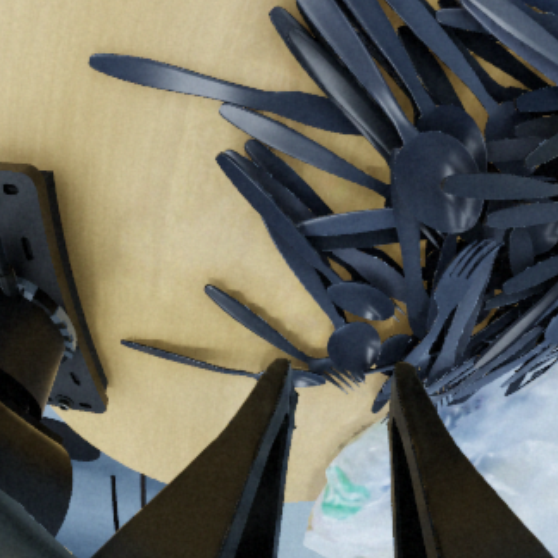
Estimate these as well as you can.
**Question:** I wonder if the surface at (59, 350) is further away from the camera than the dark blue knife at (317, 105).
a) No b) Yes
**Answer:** b)

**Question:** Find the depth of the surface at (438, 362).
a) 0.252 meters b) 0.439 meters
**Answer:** a)

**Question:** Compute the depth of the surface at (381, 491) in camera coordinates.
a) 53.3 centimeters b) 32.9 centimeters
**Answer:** b)

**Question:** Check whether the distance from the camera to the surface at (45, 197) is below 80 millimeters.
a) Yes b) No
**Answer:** b)

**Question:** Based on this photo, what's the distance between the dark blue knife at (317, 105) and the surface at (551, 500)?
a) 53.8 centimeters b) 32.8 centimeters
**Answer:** b)

